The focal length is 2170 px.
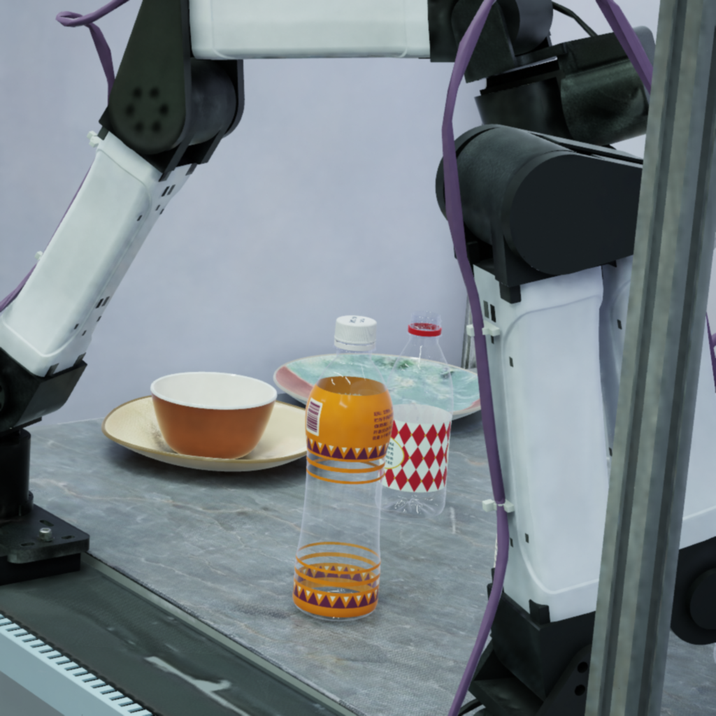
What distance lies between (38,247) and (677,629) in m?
0.988

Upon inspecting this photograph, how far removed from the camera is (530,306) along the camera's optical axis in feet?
3.671

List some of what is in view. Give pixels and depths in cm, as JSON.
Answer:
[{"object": "orange drink bottle", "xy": [335, 437], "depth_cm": 154.8}, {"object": "orange-brown bowl", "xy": [235, 401], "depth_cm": 198.7}]

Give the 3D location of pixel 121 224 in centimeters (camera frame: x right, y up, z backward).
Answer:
(-17.1, 9.6, -156.9)

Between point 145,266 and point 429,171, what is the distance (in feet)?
1.199

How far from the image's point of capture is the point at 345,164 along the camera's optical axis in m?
2.243

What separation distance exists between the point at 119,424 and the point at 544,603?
850 millimetres

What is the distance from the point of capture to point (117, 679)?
4.796 ft

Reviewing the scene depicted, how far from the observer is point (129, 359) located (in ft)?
6.988

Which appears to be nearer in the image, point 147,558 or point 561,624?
point 561,624

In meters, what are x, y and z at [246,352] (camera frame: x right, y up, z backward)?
(-0.114, 0.005, -2.218)

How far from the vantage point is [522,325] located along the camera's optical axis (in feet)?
3.692

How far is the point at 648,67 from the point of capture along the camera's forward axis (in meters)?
1.150

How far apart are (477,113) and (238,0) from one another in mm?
881

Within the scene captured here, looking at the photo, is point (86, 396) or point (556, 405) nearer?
point (556, 405)

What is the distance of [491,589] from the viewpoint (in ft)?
4.020

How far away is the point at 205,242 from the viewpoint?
2154mm

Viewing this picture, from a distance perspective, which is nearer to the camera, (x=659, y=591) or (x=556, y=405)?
(x=659, y=591)
